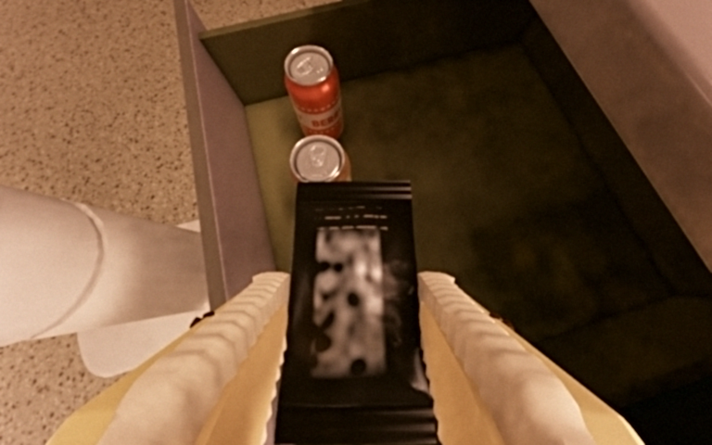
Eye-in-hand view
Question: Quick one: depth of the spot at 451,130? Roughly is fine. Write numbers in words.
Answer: Thirty-six centimetres.

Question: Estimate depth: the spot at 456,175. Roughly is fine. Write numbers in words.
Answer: Thirty-four centimetres.

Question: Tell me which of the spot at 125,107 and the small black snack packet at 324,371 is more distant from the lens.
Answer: The spot at 125,107.

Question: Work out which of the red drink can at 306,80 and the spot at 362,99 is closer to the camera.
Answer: The red drink can at 306,80.

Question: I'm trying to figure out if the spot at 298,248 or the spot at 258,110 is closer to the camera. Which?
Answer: The spot at 298,248.

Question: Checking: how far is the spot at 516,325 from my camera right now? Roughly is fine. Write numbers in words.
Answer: Twenty-nine centimetres.

